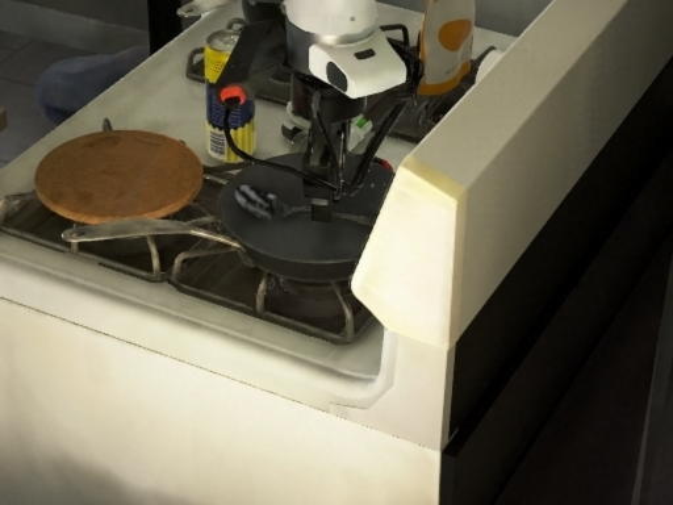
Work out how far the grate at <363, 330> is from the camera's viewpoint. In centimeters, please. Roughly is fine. about 170 centimeters
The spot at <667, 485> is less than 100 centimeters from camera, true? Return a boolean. false
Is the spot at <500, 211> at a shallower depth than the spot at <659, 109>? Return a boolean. true
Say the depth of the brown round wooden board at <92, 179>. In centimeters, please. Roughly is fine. about 184 centimeters
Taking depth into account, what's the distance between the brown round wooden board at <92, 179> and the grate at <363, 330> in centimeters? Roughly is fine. about 36 centimeters
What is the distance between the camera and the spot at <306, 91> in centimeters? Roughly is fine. about 167 centimeters
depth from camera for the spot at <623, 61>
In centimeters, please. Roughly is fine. about 180 centimeters
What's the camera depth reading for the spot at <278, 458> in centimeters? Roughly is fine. about 170 centimeters
